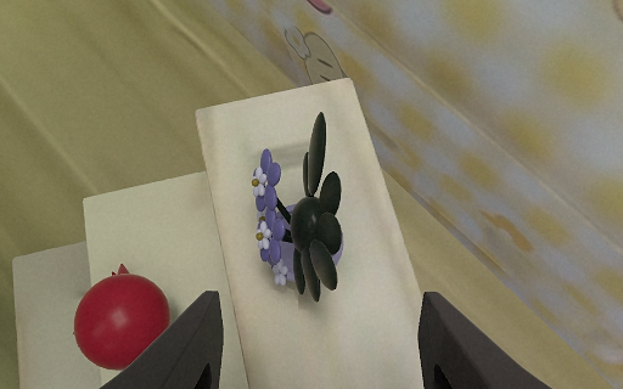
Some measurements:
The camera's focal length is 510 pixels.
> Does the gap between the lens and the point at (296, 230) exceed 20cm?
No
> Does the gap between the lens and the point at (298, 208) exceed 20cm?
No
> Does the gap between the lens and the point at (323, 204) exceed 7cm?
Yes
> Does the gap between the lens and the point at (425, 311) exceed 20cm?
No
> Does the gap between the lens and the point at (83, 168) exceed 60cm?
No
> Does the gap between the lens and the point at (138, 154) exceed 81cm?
No
